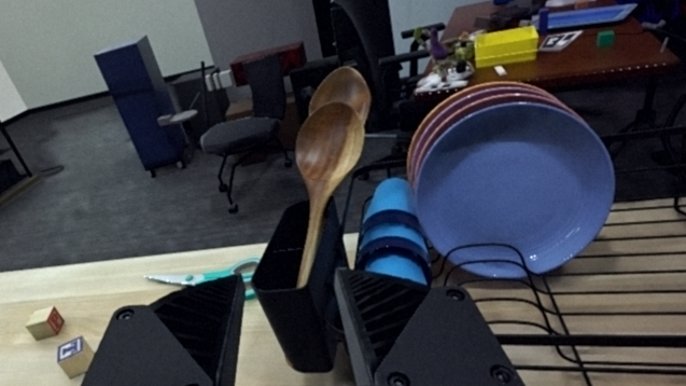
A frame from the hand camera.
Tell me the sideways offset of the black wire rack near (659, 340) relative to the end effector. For the black wire rack near (659, 340): 22.6 cm right.
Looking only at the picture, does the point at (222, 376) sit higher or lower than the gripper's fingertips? In the picture, the point at (222, 376) appears lower than the gripper's fingertips.
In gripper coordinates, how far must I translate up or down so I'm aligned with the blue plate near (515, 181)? The up/down offset of the blue plate near (515, 181) from the tool axis, in the gripper's own frame, is 5.9 cm down.
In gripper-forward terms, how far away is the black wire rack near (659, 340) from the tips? 1.4 cm in the pointing direction.
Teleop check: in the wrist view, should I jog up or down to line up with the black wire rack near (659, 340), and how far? Jog 6.8 cm down.
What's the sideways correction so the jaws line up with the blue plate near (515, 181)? 23.7 cm right.
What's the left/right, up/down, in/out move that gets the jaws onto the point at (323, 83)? Go 4.9 cm right, 1.7 cm up and 30.6 cm forward.
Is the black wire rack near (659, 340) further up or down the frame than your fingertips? The black wire rack near (659, 340) is further down in the frame.
